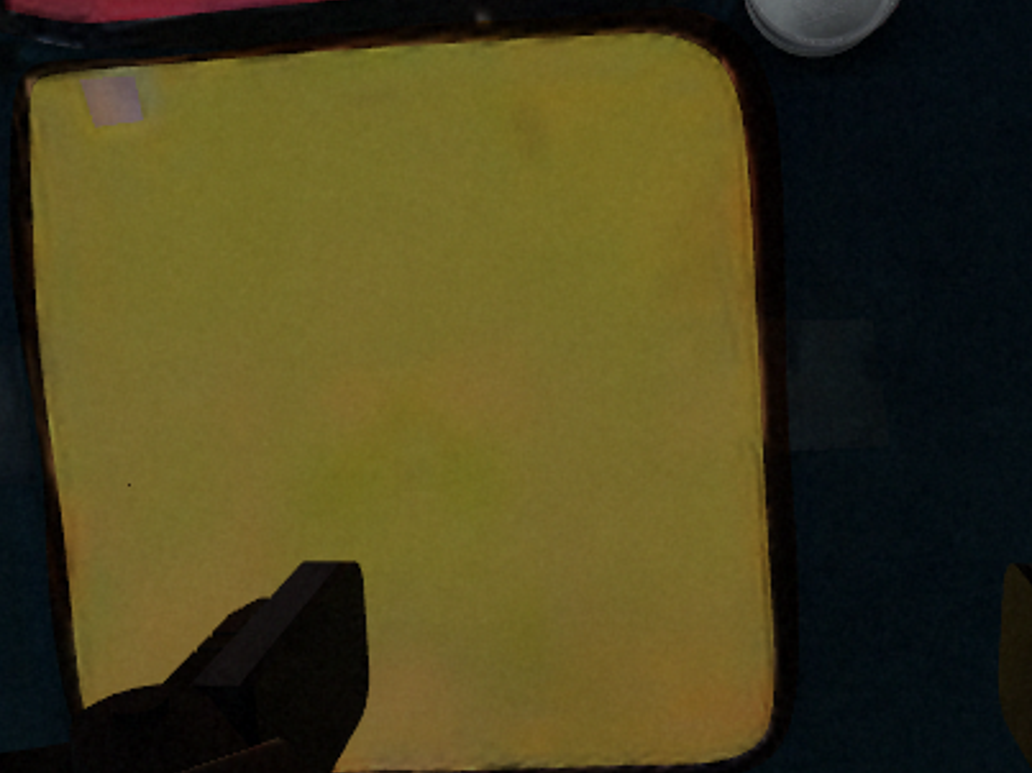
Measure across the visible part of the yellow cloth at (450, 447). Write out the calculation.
Real size ≈ 33.5 cm
Edge pixels: (43, 489), (883, 404)
Size in the image = √((883 - 43)² + (489 - 404)²) = 844 px
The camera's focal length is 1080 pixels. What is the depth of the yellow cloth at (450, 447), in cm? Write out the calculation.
Distance from the camera = focal length × real size / size in the image = 1080 × 33.5 / 844 = 42.9 cm
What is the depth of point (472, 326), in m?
0.42
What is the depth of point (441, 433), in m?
0.42
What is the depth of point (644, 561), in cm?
42.3
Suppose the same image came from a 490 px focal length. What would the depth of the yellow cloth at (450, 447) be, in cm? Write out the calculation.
Distance from the camera = focal length × real size / size in the image = 490 × 33.5 / 844 = 19.4 cm
